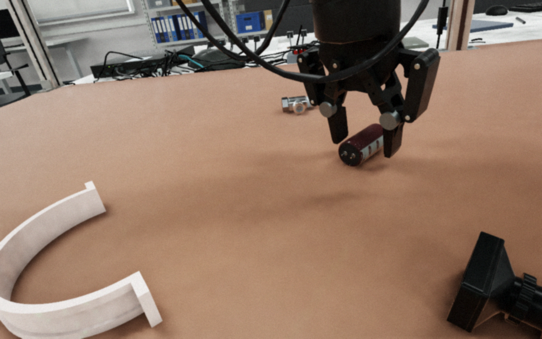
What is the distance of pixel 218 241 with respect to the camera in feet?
0.881

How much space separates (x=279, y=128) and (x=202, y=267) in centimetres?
27.5

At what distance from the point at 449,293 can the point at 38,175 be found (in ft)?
1.618

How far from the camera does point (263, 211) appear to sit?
0.299 meters

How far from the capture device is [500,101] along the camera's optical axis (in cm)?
46.6

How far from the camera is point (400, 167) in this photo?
33.9 centimetres

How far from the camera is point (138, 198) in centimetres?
34.6

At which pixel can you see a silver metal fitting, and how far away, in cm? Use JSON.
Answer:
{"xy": [304, 101], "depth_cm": 52.7}

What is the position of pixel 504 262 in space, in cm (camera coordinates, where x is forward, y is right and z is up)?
(17.7, 13.0, -5.2)

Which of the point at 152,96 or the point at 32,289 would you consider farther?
the point at 152,96

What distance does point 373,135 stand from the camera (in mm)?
352

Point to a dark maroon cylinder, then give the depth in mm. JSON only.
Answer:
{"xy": [351, 154], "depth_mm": 343}

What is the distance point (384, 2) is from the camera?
0.245 meters

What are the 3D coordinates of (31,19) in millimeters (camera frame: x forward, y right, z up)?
(921, -692, 432)

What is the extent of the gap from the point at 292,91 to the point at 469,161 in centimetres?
38.6

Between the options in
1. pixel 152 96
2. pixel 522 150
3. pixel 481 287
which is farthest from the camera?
pixel 152 96

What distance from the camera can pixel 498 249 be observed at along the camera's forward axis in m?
0.183

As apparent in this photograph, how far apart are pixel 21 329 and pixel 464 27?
3.093 ft

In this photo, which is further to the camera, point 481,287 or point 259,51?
point 259,51

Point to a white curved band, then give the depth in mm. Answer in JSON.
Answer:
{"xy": [97, 320], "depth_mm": 203}
